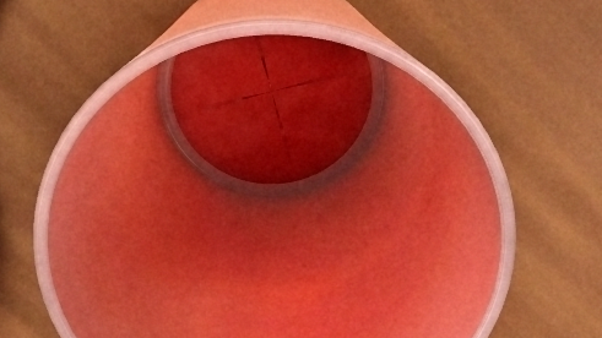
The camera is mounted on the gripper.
Prompt: Say how far the tool tip is from the pink cup. In cm, please. A rough figure will do. Digits only.
Response: 6

Prompt: What distance lies between the point at x=12, y=125 and the tips of the gripper, in cm? A rough figure will do. Digits only.
Response: 7

Prompt: what sideways move puts the gripper in line with the point at x=58, y=127, in cm? A rough figure will do. Digits only. Count right as positive.
Response: -3

Prompt: Question for the scene: gripper goes 4 cm ahead in its facing direction — is the point at x=58, y=127 still beyond it? (Y/N)
Response: Y

